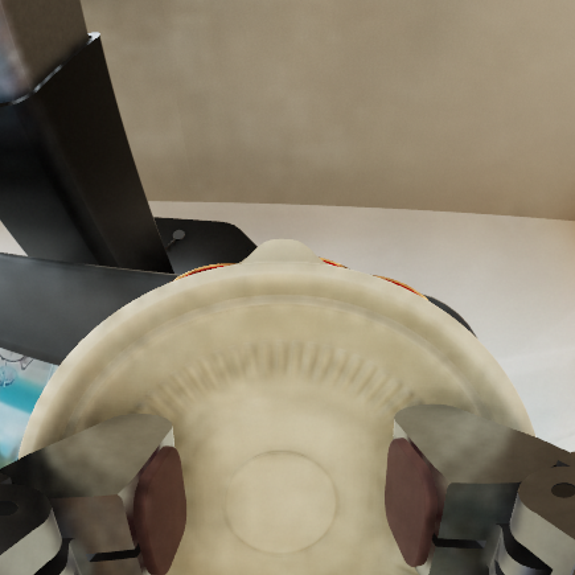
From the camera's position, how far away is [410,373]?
0.111 meters

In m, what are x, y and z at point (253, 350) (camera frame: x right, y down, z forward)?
(-0.012, 0.022, 0.122)

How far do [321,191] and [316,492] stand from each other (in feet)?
3.586

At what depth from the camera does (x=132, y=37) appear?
64.1 centimetres

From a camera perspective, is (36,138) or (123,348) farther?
(36,138)

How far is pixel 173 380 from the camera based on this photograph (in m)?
0.114

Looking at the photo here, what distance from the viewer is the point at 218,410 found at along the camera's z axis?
0.408 ft

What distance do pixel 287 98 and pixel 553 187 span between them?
3.548ft

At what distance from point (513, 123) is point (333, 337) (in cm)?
111.7

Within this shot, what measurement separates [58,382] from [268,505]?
79 millimetres

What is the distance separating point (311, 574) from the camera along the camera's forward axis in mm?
96

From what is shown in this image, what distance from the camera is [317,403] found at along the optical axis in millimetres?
128

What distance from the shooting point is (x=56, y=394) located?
0.080 metres

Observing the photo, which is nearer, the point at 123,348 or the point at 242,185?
the point at 123,348

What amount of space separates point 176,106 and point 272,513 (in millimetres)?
968

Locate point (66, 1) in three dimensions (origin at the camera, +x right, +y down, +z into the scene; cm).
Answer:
(-19.2, -23.7, 18.6)

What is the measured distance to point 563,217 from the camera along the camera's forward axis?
1.219m

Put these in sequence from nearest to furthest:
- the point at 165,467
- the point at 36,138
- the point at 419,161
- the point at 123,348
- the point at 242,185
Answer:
the point at 165,467, the point at 123,348, the point at 36,138, the point at 419,161, the point at 242,185

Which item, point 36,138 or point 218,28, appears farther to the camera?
point 218,28

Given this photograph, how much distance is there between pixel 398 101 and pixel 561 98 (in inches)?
21.96

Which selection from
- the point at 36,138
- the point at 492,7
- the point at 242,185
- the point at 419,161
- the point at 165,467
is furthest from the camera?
the point at 242,185

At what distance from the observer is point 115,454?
7.1 centimetres

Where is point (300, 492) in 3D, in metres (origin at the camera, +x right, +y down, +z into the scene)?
(0.005, 0.073, 0.112)
